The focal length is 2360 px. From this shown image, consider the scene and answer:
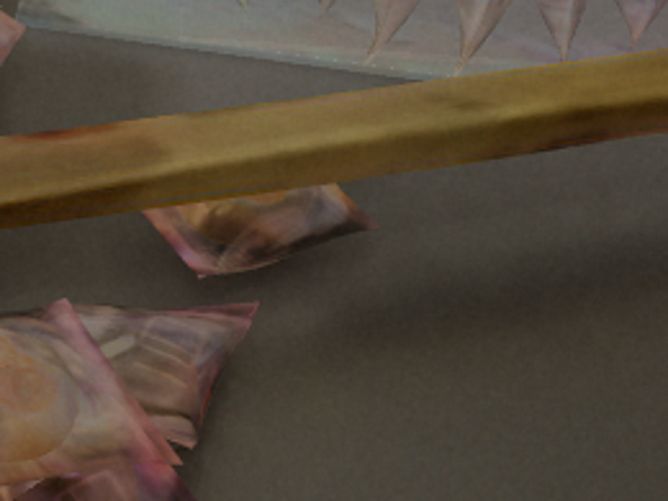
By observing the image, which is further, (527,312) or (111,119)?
(111,119)

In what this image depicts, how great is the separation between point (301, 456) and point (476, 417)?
0.229 feet

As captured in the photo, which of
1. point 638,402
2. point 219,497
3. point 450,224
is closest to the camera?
point 219,497

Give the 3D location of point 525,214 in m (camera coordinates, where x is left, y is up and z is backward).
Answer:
(-0.078, 0.015, -0.972)

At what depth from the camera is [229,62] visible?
103.4cm

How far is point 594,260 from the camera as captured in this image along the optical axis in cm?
95.3

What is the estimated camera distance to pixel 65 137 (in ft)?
2.828

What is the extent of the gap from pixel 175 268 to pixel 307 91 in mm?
134

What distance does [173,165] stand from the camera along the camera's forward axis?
2.836 ft

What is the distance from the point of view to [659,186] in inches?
39.16

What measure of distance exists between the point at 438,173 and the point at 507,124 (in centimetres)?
7.6

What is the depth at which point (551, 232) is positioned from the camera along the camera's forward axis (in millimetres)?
964

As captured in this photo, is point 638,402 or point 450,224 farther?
point 450,224

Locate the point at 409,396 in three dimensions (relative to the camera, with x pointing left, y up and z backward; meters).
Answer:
(-0.028, -0.054, -0.881)

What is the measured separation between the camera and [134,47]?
1.036 meters

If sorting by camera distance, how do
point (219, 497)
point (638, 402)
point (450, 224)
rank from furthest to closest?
point (450, 224)
point (638, 402)
point (219, 497)

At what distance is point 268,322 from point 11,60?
0.196 meters

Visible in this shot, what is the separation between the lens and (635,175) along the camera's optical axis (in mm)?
999

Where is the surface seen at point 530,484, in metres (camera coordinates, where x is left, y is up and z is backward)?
(-0.070, -0.084, -0.852)

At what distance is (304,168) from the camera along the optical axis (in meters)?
0.890

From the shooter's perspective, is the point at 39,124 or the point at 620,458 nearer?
the point at 620,458

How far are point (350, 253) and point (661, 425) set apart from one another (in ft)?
0.471

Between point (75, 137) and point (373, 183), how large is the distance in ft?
0.526
